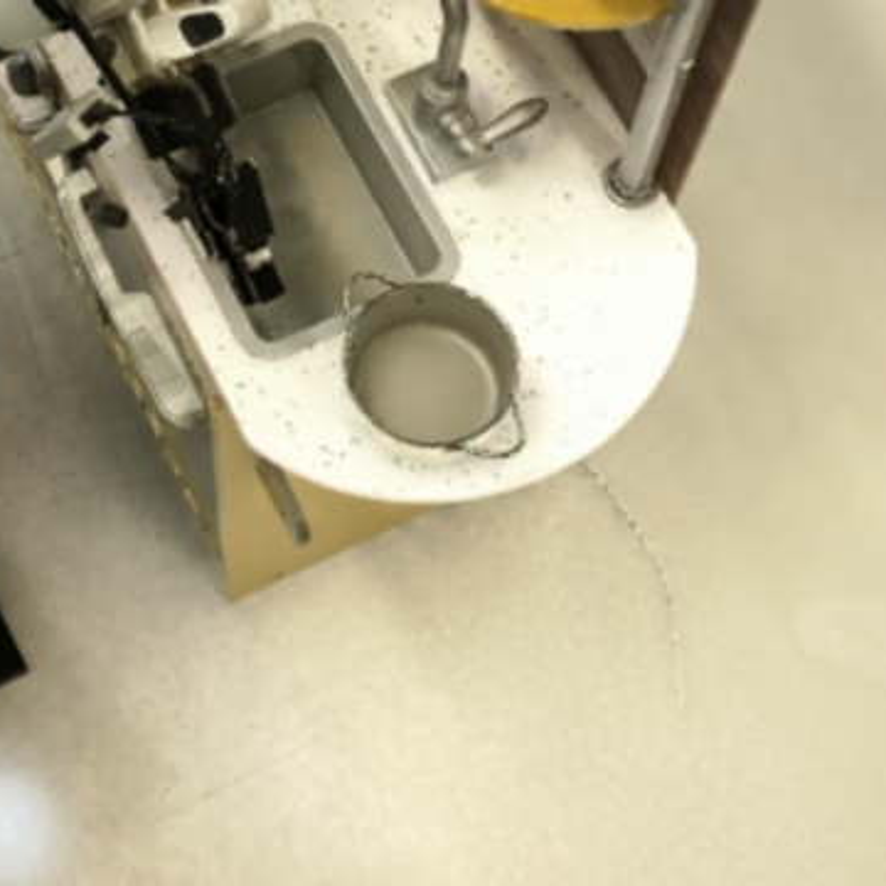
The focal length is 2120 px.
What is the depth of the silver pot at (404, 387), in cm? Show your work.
True span ~ 13.2 cm
Edge pixels: (434, 283), (434, 462)
Span in pixels = 462 - 283 = 179 px
Distance = focal length * true span / span in pixels = 2120 * 13.2 / 179 = 156.3 cm
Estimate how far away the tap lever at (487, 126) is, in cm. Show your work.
True span ~ 7.0 cm
Edge pixels: (455, 147), (533, 98)
Span in pixels = sqrt((533 - 455)**2 + (147 - 98)**2) = 92 px
Distance = focal length * true span / span in pixels = 2120 * 7.0 / 92 = 161.3 cm
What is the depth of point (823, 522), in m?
2.177
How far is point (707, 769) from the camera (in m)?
2.085
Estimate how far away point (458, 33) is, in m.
1.528
